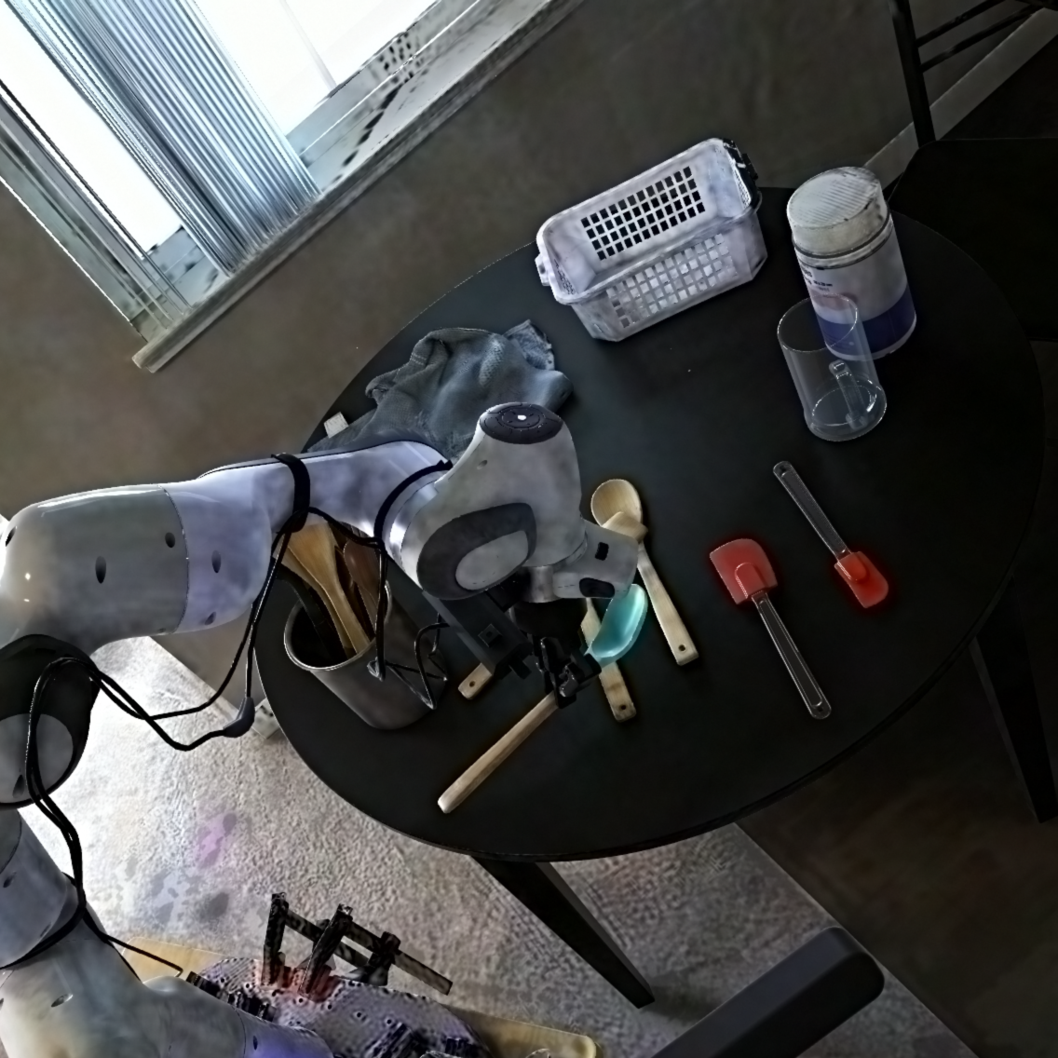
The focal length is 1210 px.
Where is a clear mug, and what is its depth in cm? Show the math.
Location: (853, 386)
Opposite edges: (809, 297), (855, 437)
Apparent size = √((855 − 809)² + (437 − 297)²) = 147 px
Real size ≈ 17.1 cm
Distance = focal length × real size ÷ apparent size = 1210 × 17.1 ÷ 147 = 140.8 cm
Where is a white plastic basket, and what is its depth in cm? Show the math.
Location: (716, 233)
Opposite edges: (554, 296), (760, 193)
Apparent size = √((760 − 554)² + (296 − 193)²) = 230 px
Real size ≈ 29.5 cm
Distance = focal length × real size ÷ apparent size = 1210 × 29.5 ÷ 230 = 155.2 cm
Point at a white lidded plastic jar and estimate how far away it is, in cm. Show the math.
Location: (830, 237)
Opposite edges: (803, 276), (900, 252)
Apparent size = √((900 − 803)² + (276 − 252)²) = 100 px
Real size ≈ 10.9 cm
Distance = focal length × real size ÷ apparent size = 1210 × 10.9 ÷ 100 = 131.9 cm
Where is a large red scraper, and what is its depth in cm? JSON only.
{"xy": [737, 570], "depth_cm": 137.9}
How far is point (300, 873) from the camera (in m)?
2.400
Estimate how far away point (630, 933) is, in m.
2.022
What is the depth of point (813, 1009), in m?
0.592
